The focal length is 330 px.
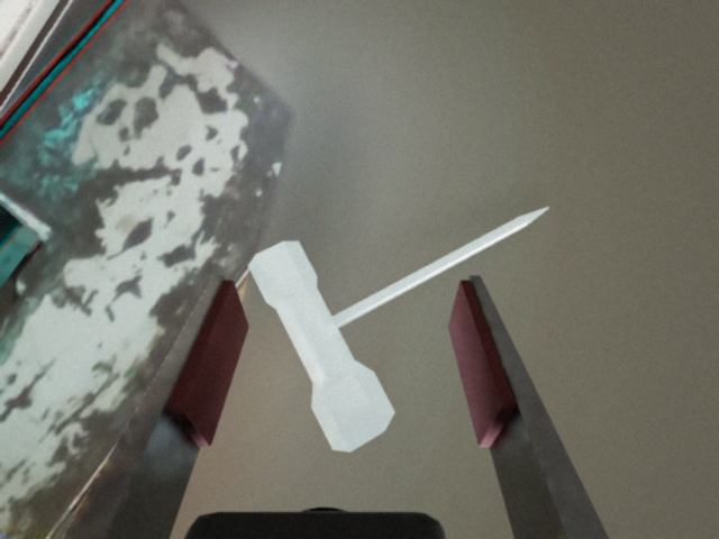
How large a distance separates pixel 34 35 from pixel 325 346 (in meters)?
0.23

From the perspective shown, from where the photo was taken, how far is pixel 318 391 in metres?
0.14

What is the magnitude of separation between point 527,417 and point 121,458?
0.270 ft

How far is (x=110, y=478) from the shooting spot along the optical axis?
0.204ft

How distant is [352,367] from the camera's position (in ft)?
0.47

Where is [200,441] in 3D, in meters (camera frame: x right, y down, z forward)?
(-0.041, 0.045, 0.086)

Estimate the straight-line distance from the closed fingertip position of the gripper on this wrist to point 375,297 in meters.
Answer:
0.04

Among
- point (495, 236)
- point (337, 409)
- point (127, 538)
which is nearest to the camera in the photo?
point (127, 538)

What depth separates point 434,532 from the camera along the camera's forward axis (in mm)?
29

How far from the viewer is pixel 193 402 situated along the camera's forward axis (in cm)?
8.0

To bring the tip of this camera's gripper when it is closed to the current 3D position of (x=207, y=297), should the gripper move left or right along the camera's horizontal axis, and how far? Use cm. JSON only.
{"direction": "left", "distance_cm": 4.1}

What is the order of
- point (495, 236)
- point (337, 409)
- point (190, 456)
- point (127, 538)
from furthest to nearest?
point (495, 236), point (337, 409), point (190, 456), point (127, 538)

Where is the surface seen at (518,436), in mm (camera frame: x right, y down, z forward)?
(35, 36, 73)

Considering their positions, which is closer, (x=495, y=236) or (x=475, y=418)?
(x=475, y=418)

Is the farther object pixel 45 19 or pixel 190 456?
pixel 45 19

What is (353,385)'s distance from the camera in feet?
0.45

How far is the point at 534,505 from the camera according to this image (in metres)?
0.07

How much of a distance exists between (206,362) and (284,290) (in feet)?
0.19

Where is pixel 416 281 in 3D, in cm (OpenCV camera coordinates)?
(2.7, 0.6, 15.7)

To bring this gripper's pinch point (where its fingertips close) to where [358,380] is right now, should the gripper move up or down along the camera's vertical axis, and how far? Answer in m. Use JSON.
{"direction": "down", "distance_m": 0.035}

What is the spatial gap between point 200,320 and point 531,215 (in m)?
0.16

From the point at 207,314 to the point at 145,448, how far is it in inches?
1.39

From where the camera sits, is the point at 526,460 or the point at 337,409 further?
the point at 337,409

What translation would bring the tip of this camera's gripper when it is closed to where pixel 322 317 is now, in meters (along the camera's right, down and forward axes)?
(-0.012, 0.009, 0.033)

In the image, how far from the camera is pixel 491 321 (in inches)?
3.57

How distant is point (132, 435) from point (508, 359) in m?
0.09

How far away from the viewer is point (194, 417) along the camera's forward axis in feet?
0.26
